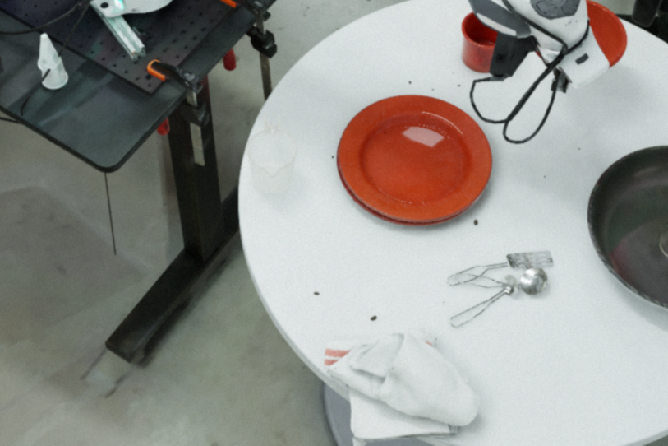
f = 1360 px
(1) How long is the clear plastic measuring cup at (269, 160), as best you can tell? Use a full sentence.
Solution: The longest side of the clear plastic measuring cup at (269, 160) is approximately 0.12 m.
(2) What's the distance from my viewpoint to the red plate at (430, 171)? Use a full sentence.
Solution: The red plate at (430, 171) has a depth from the camera of 2.28 m.
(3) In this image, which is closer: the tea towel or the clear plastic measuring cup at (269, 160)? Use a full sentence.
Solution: Comparing how far the tea towel and the clear plastic measuring cup at (269, 160) are from the camera, the nearer is the tea towel.
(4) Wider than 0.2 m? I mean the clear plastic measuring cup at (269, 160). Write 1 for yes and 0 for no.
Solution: 0
